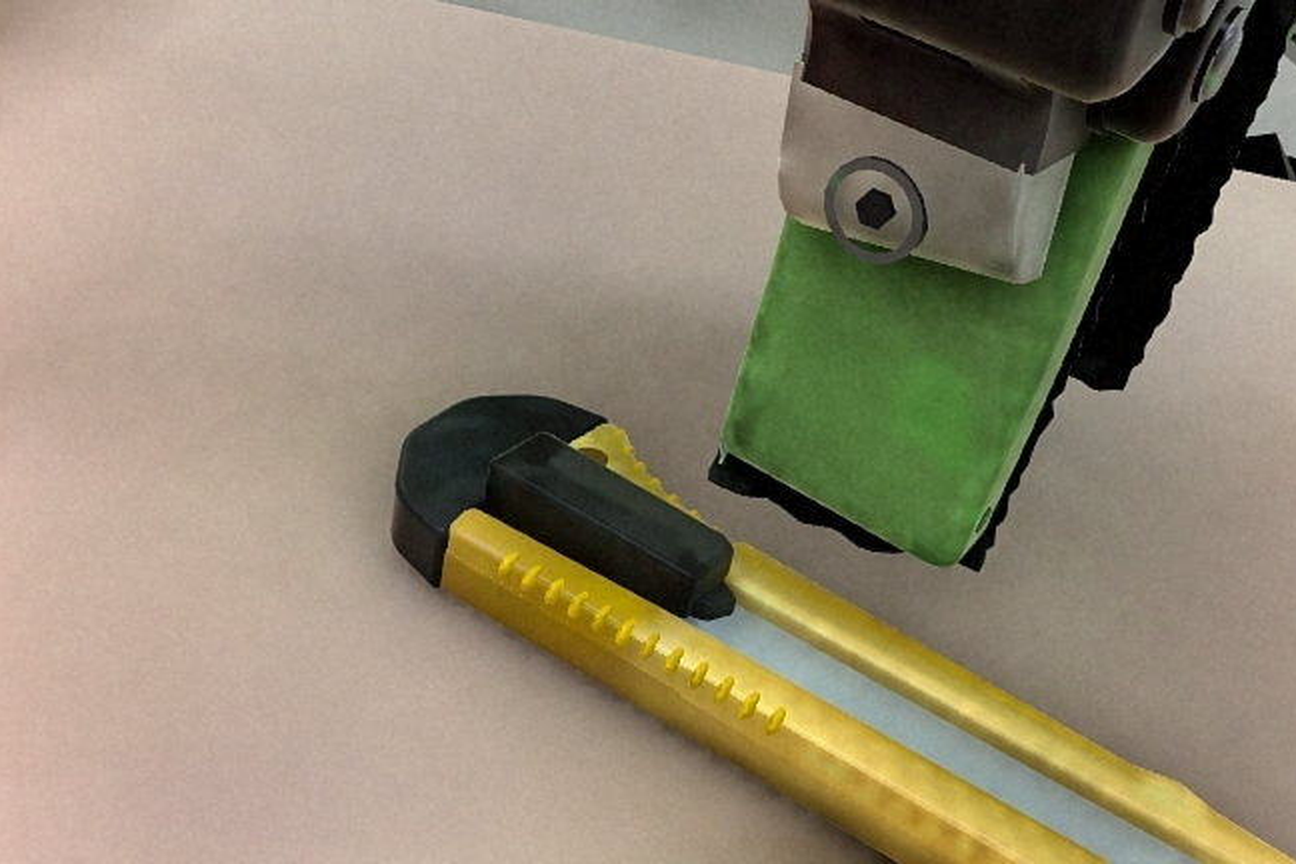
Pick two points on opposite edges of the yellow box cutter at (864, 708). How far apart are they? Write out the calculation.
Real size ≈ 2.6 cm
Endpoints: (806, 807), (908, 636)
Size in pixels = √((908 - 806)² + (807 - 636)²) = 199 px
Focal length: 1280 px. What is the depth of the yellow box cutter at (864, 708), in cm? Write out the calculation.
Depth = focal length · real size / size in pixels = 1280 · 2.6 / 199 = 16.7 cm
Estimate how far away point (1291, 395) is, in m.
0.274
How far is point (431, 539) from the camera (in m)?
0.164
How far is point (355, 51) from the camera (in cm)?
31.8
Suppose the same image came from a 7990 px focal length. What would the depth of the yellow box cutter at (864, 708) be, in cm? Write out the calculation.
Depth = focal length · real size / size in pixels = 7990 · 2.6 / 199 = 104.4 cm
